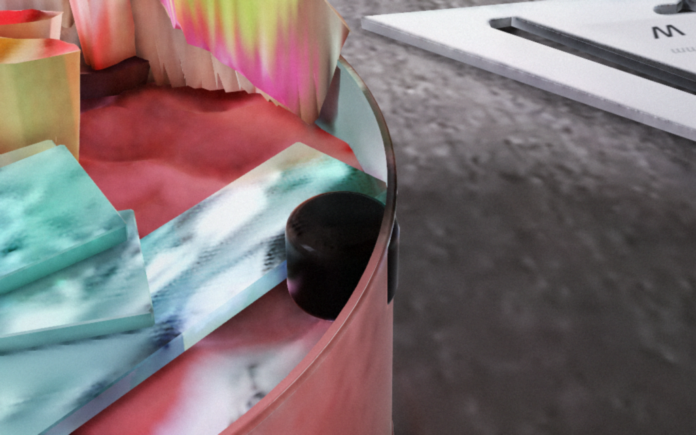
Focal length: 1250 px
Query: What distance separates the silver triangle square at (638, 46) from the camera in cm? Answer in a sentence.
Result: Relative to the camera, the silver triangle square at (638, 46) sits at a depth of 47.8 cm.
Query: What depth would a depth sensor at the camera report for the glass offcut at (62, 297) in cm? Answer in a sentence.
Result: The camera's distance to the glass offcut at (62, 297) comes out to 24.7 cm.
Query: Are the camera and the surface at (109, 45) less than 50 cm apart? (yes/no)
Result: yes
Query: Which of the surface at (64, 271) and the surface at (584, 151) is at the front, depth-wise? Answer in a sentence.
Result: Comparing the surface at (64, 271) and the surface at (584, 151), the smaller distance from the camera belongs to the surface at (64, 271).
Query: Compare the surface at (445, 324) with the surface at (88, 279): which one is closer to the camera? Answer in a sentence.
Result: Between the surface at (445, 324) and the surface at (88, 279), the lens is nearest to the surface at (88, 279).
